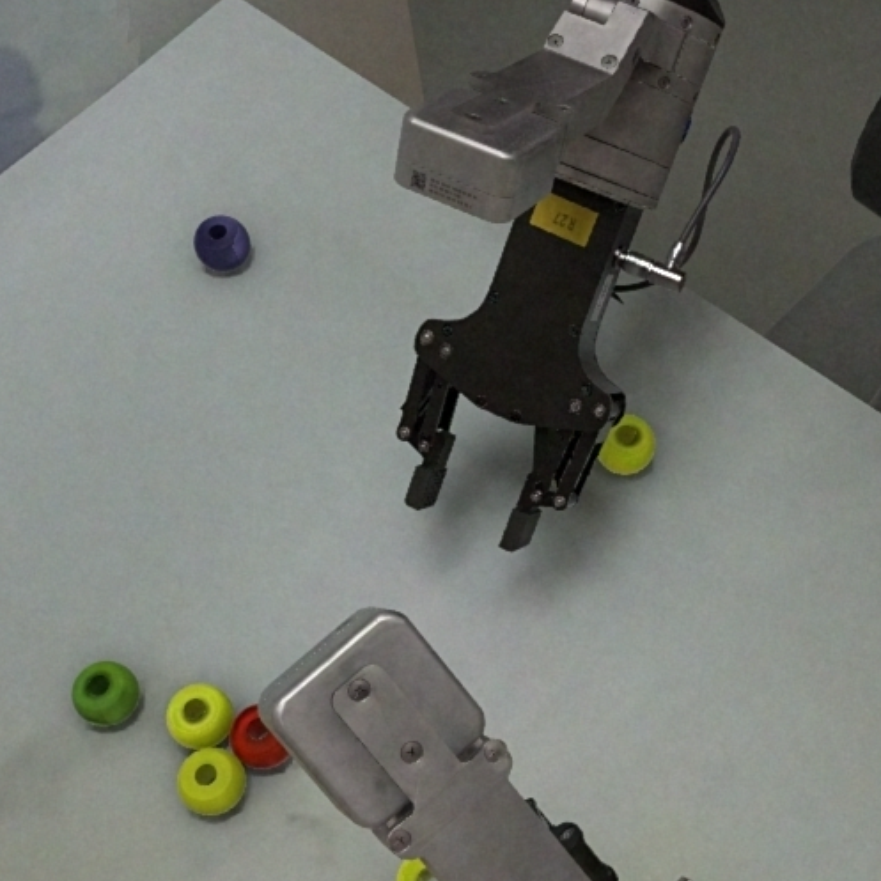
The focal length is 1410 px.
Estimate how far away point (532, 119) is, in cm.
45.3
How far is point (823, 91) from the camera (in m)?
1.737
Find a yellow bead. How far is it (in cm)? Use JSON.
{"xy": [208, 759], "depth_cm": 59.5}
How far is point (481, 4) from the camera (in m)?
1.808
